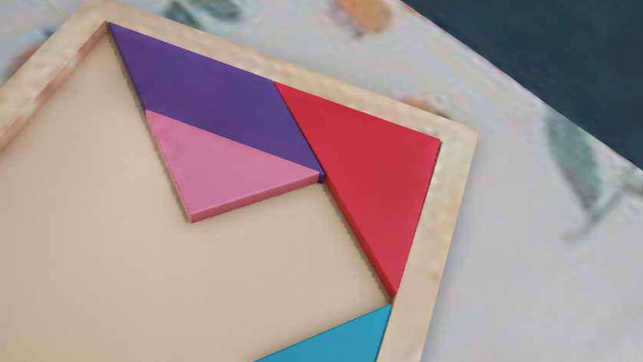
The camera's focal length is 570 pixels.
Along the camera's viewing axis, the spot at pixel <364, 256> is 13.8cm out.
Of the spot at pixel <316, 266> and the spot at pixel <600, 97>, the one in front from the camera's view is the spot at pixel <316, 266>.
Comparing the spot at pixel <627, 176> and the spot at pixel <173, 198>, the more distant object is the spot at pixel <627, 176>.
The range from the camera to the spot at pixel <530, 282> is 14.3cm.
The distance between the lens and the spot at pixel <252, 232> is 13.8cm.
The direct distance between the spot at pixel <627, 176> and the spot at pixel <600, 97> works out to 3.3cm.
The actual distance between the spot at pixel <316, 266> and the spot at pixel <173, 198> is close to 3.9cm.
